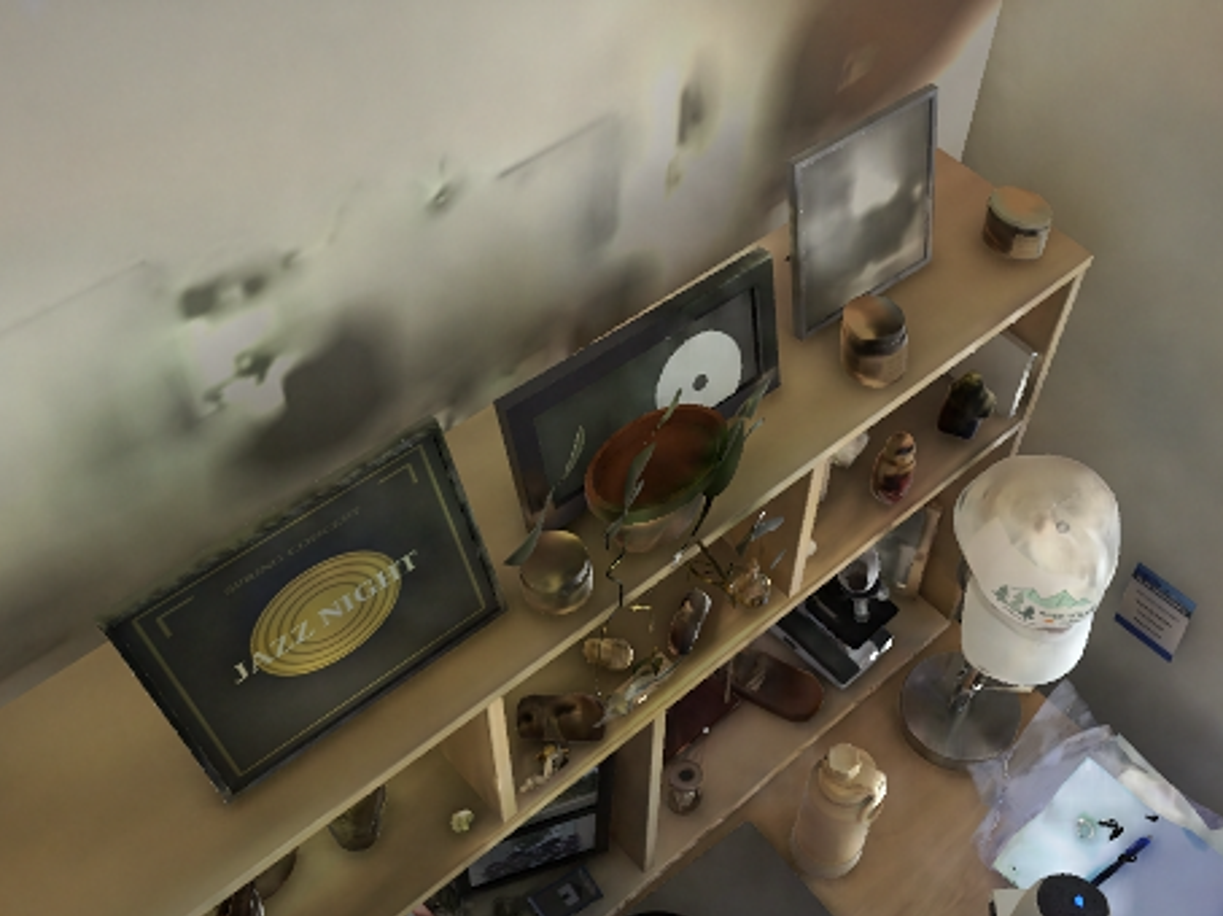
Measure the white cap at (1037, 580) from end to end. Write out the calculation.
Real size ≈ 26.1 cm
Endpoints: (1037, 455), (1037, 683)
Size in the image = 683 - 455 = 228 px
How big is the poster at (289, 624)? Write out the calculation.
Real size ≈ 27.1 cm
Endpoints: (160, 711), (468, 505)
Size in the image = √((468 - 160)² + (711 - 505)²) = 371 px
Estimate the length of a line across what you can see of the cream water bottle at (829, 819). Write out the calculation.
Real size ≈ 8.6 cm
Endpoints: (800, 811), (866, 831)
Size in the image = √((866 - 800)² + (831 - 811)²) = 69 px
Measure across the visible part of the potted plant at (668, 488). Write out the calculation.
Real size ≈ 10.9 cm
Endpoints: (598, 451), (708, 510)
Size in the image = √((708 - 598)² + (510 - 451)²) = 125 px
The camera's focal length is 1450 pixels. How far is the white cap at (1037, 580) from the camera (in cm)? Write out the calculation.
Depth = focal length · real size / size in the image = 1450 · 26.1 / 228 = 166.0 cm
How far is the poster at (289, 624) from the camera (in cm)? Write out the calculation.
Depth = focal length · real size / size in the image = 1450 · 27.1 / 371 = 105.9 cm
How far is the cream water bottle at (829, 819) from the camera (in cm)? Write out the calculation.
Depth = focal length · real size / size in the image = 1450 · 8.6 / 69 = 180.7 cm
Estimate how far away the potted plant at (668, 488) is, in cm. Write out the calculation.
Depth = focal length · real size / size in the image = 1450 · 10.9 / 125 = 126.4 cm
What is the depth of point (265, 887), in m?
1.35
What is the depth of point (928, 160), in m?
1.44
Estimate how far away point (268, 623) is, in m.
1.06
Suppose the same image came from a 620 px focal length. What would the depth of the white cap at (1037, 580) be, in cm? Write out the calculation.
Depth = focal length · real size / size in the image = 620 · 26.1 / 228 = 71.0 cm
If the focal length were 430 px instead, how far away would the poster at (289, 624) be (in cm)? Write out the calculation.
Depth = focal length · real size / size in the image = 430 · 27.1 / 371 = 31.4 cm
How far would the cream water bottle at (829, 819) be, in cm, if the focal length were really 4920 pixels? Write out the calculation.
Depth = focal length · real size / size in the image = 4920 · 8.6 / 69 = 613.2 cm
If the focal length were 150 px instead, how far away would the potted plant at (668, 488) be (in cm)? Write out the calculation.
Depth = focal length · real size / size in the image = 150 · 10.9 / 125 = 13.1 cm
